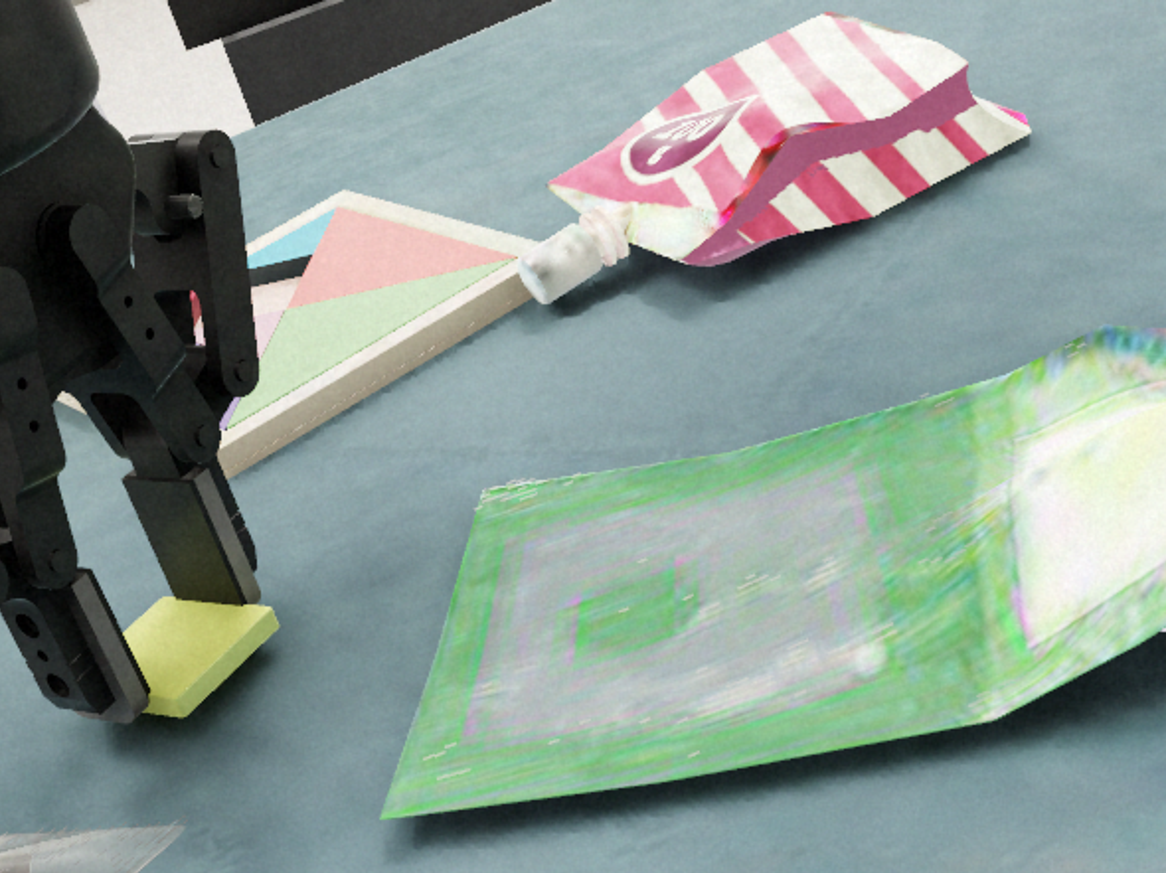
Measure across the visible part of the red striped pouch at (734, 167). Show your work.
Real span ≈ 11.1 cm
Edge pixels: (591, 236), (965, 59)
Span in the image = √((965 - 591)² + (236 - 59)²) = 414 px
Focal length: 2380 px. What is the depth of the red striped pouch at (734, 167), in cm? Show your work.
Distance from the camera = focal length × real span / span in the image = 2380 × 11.1 / 414 = 63.8 cm
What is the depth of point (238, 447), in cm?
62.7
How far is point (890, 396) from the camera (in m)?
0.560
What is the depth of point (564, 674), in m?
0.499
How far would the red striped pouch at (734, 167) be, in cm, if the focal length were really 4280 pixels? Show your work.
Distance from the camera = focal length × real span / span in the image = 4280 × 11.1 / 414 = 114.8 cm
